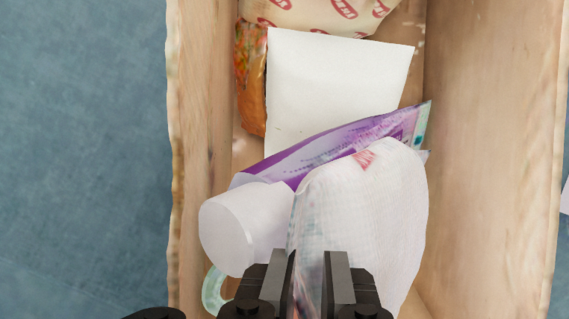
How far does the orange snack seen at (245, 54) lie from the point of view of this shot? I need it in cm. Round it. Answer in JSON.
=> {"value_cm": 30}
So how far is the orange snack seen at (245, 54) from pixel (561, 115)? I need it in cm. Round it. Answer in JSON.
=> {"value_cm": 17}
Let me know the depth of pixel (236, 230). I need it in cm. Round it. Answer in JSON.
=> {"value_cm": 21}
